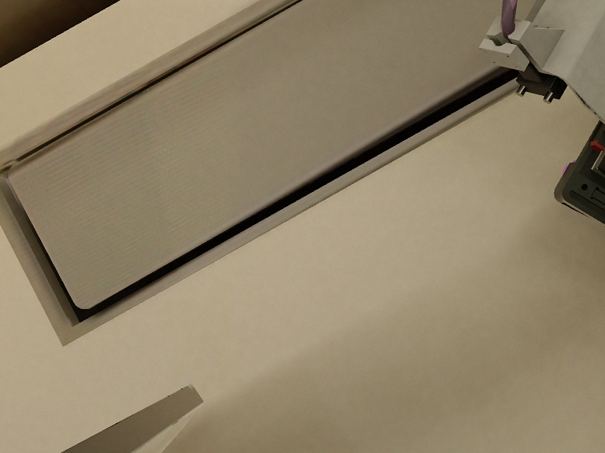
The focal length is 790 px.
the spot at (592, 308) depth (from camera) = 49 centimeters
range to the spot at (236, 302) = 50 centimeters
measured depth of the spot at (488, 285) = 49 centimeters
